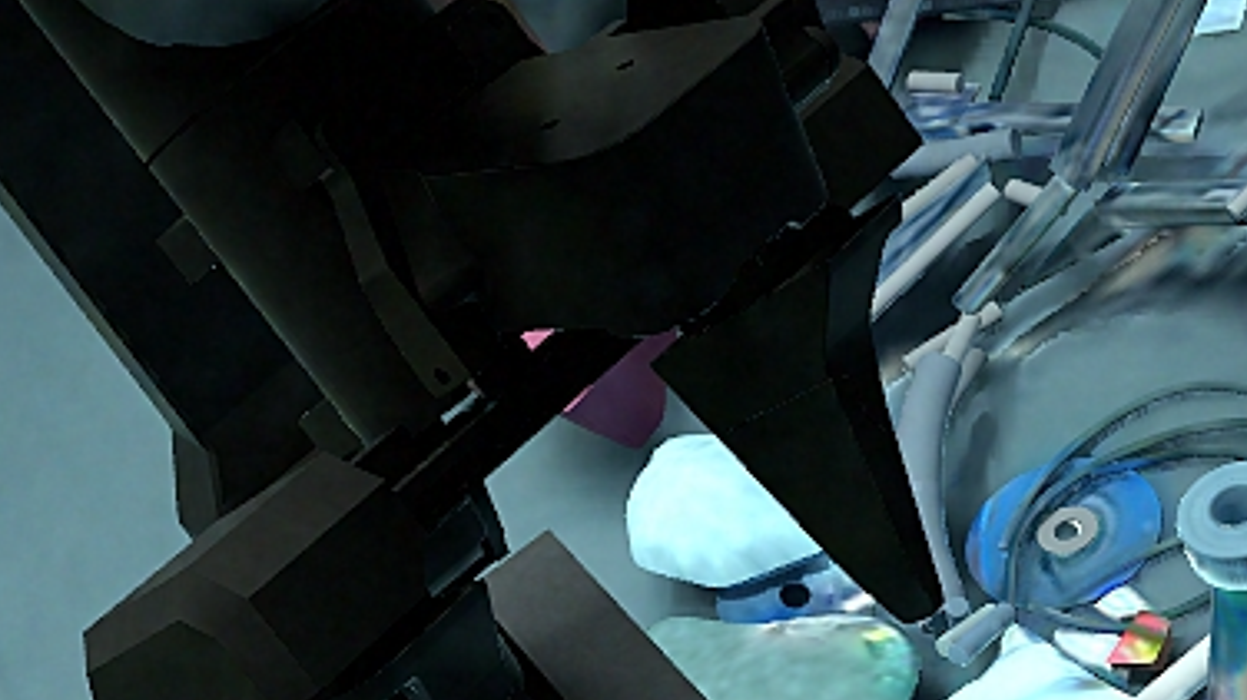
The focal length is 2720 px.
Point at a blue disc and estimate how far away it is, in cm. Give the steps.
Position in the image: (1043, 565)
Opposite edges: (1014, 589), (1157, 495)
Size in the image = √((1157 − 1014)² + (589 − 495)²) = 171 px
Physical size ≈ 8.8 cm
Depth = focal length × physical size / size in the image = 2720 × 8.8 / 171 = 140.0 cm
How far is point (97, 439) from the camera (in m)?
1.765
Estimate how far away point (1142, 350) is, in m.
1.465
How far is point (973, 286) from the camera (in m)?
1.447
